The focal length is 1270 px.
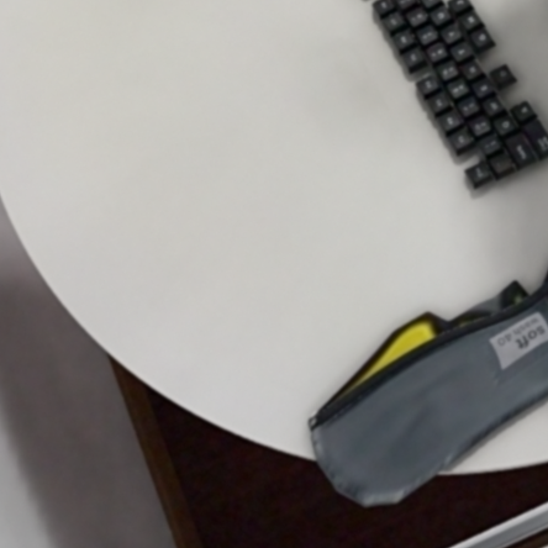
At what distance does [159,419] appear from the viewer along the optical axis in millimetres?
1783

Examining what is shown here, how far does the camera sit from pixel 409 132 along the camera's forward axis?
101.9 cm

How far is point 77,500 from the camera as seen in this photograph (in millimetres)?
1357

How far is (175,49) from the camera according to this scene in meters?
1.077

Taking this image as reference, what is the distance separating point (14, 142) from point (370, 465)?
0.408 m

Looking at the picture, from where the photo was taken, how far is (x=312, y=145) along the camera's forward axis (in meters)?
1.033

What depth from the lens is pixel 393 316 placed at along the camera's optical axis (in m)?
0.989

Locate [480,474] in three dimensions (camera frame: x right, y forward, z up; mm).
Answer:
(270, 1680, -260)

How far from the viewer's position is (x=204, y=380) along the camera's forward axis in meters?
1.008

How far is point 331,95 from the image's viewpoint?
104.0 cm

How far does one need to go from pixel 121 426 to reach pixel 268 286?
2.232ft

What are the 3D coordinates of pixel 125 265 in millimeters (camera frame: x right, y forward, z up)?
(-120, 1042, 7)

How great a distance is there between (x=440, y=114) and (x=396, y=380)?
0.710 feet

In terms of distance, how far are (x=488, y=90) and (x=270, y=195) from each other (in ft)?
0.638

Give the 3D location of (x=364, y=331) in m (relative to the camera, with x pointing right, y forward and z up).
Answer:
(0.070, 0.991, -0.044)

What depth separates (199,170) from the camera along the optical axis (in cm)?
104.8

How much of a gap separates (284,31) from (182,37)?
0.292 feet
